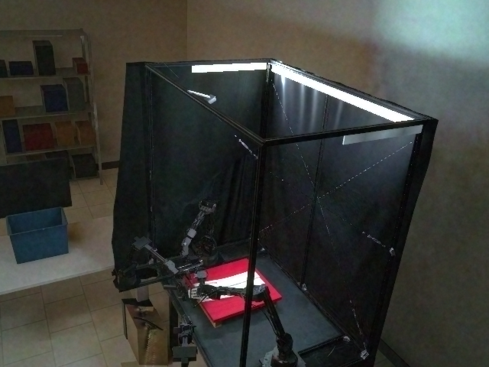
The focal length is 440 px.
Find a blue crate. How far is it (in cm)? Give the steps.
Pixel: (47, 232)
Edges: (34, 211), (44, 258)
Size in the image = √((44 - 34)² + (258 - 211)²) = 48 px
True size ≈ 33.3 cm
Distance from the camera = focal length · true size / size in the image = 440 · 33.3 / 48 = 305.2 cm
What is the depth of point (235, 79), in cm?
262.5
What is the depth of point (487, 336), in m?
2.52
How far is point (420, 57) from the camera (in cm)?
261.9
